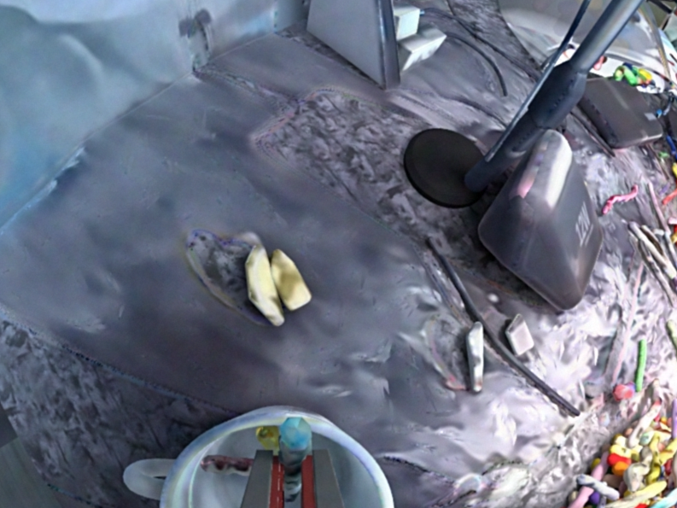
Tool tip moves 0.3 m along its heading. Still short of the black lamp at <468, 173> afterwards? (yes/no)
no
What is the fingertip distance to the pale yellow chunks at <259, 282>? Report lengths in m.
0.120 m
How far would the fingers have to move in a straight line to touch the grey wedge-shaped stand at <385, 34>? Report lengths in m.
0.270 m
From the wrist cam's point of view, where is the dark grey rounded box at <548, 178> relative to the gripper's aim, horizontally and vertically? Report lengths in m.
right by 0.134 m; up by 0.091 m
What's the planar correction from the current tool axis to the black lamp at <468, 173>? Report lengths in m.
right by 0.114 m; up by 0.094 m
